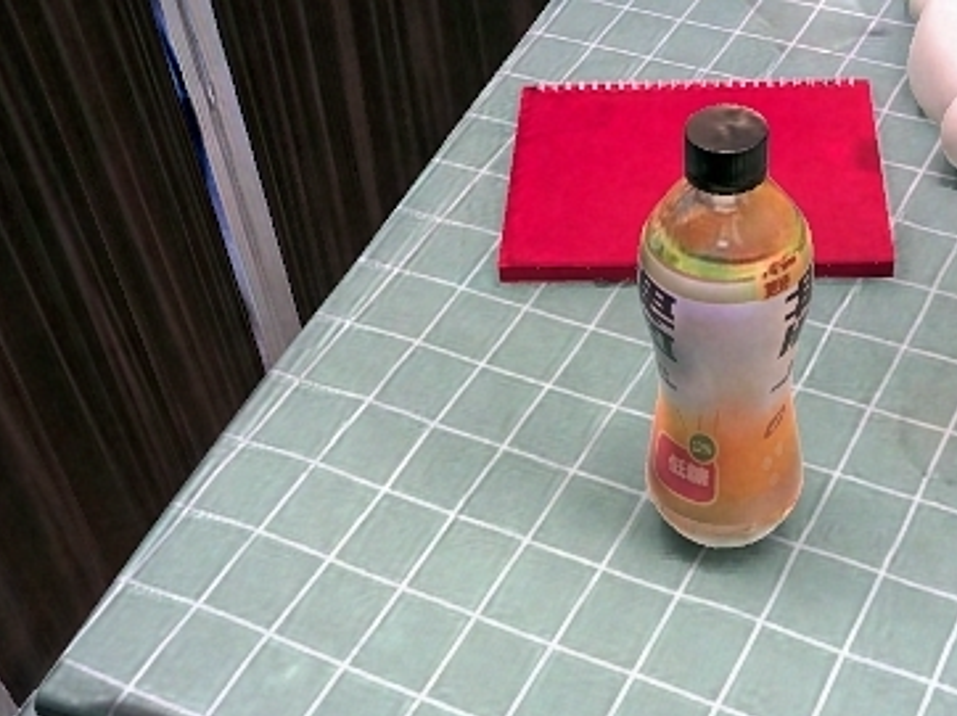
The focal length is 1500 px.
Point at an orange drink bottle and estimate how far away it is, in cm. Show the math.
Pixel: (712, 254)
Edges: (655, 360), (795, 360)
Apparent size = 795 - 655 = 140 px
Physical size ≈ 5.5 cm
Distance from the camera = focal length × physical size / apparent size = 1500 × 5.5 / 140 = 58.9 cm
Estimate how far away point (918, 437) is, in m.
0.713
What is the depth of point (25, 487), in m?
1.091
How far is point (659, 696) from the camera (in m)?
0.623
